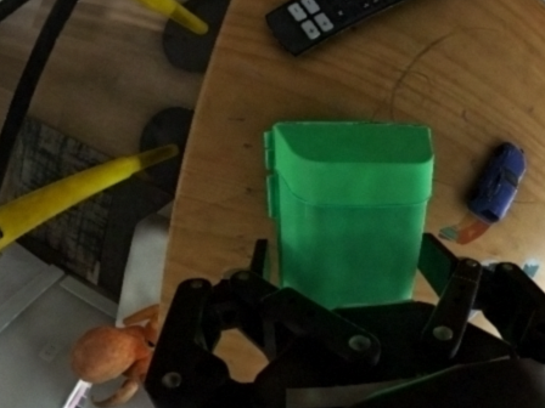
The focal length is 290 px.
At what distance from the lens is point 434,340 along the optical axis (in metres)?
0.064

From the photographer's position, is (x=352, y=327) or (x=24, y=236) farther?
(x=24, y=236)

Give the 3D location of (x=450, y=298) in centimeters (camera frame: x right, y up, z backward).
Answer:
(5.9, -3.0, -8.0)

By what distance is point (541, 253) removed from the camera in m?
0.207

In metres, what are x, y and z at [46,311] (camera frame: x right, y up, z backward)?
(-1.153, -0.514, -1.094)

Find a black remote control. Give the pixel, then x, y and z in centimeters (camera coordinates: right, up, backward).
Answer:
(326, 9), at (3.3, 12.6, -15.6)

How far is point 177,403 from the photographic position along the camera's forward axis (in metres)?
0.058

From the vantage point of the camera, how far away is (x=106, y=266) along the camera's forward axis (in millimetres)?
1326

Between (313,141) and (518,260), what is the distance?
0.845 feet

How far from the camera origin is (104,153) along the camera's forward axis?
116.1cm

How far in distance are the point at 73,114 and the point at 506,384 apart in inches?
60.16

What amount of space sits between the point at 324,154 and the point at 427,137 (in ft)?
0.175

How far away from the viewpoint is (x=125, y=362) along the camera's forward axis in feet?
2.215

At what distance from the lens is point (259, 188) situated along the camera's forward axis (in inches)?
8.28

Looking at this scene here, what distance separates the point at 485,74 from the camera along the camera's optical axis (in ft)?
0.555

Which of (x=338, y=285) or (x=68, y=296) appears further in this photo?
(x=68, y=296)

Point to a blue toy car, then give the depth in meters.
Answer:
[488,207], 0.179 meters

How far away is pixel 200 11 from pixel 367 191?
45.69 inches

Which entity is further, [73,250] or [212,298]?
[73,250]
